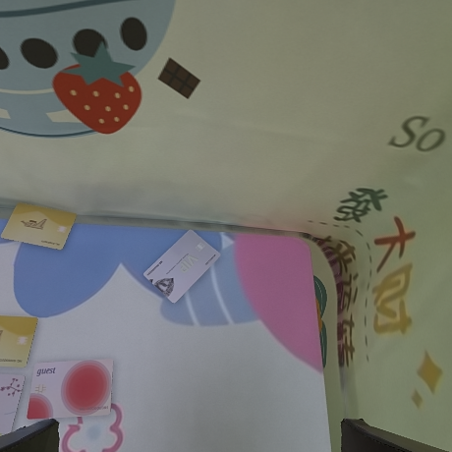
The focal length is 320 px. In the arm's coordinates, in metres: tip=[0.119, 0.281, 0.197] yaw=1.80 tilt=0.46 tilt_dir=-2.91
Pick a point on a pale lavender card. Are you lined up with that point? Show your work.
Pale lavender card: pixel (168, 272)
Where the gripper would land: (196, 401)
Error right in the image ≈ -0.035 m
Error up in the image ≈ 0.142 m
Image right, in the arm's axes = (cos(yaw), sin(yaw)) = (cos(1.80), sin(1.80)) = (-0.227, 0.974)
Image up, in the arm's axes = (-sin(yaw), cos(yaw)) = (-0.974, -0.227)
Move = error right × image right + error up × image up = -0.035 × (-0.227, 0.974) + 0.142 × (-0.974, -0.227) = (-0.130, -0.066) m
Target = tip + move = (0.119, 0.281) + (-0.130, -0.066) = (-0.011, 0.215) m
Distance to move = √((-0.130)² + (-0.066)²) = 0.146 m
Lined up (within 0.02 m)? 0.146 ≥ 0.02, so no
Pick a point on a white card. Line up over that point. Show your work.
White card: pixel (71, 389)
Where the gripper would land: (196, 401)
Error right in the image ≈ -0.134 m
Error up in the image ≈ 0.012 m
Image right, in the arm's axes = (cos(yaw), sin(yaw)) = (cos(1.80), sin(1.80)) = (-0.227, 0.974)
Image up, in the arm's axes = (-sin(yaw), cos(yaw)) = (-0.974, -0.227)
Move = error right × image right + error up × image up = -0.134 × (-0.227, 0.974) + 0.012 × (-0.974, -0.227) = (0.019, -0.133) m
Target = tip + move = (0.119, 0.281) + (0.019, -0.133) = (0.138, 0.148) m
Distance to move = √(0.019² + (-0.133)²) = 0.134 m
Lined up before the move (within 0.02 m)? 0.134 ≥ 0.02, so no
